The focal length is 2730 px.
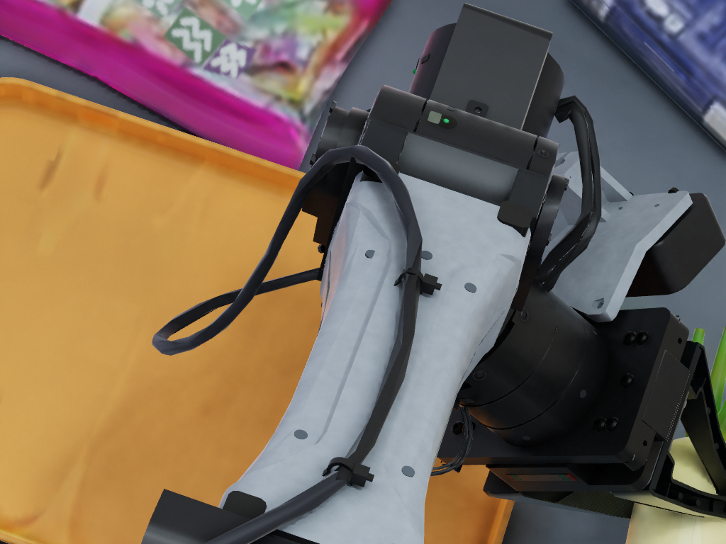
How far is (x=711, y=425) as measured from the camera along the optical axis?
3.598ft

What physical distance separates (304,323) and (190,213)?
76 millimetres

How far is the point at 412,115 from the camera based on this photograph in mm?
940

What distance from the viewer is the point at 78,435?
1237 mm

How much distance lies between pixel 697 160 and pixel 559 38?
0.090 m

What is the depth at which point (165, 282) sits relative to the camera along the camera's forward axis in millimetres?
1264

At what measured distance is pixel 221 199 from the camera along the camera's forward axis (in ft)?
4.200

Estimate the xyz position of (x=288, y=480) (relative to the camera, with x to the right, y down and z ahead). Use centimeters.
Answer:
(-2.2, 6.1, 79.3)

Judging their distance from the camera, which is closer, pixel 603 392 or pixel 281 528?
pixel 281 528

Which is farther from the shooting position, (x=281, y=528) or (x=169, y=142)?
(x=169, y=142)

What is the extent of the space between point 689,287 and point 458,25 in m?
0.304

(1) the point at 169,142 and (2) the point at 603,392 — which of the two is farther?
(1) the point at 169,142

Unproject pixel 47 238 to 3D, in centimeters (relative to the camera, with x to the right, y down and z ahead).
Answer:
(-14.7, -1.6, 126.8)

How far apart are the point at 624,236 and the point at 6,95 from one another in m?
0.347

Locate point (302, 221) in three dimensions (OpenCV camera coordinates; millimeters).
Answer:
(-28, -24, 1279)

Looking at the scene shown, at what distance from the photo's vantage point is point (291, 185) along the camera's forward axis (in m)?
1.278

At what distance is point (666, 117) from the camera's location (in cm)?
131.5

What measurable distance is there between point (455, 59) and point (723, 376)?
0.693ft

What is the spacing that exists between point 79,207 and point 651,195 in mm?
301

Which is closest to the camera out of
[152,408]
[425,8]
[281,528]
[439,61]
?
[281,528]

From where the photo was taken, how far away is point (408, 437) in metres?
0.821

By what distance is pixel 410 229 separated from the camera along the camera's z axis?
876 millimetres

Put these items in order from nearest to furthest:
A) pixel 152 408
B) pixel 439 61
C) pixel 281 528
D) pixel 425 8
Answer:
1. pixel 281 528
2. pixel 439 61
3. pixel 152 408
4. pixel 425 8
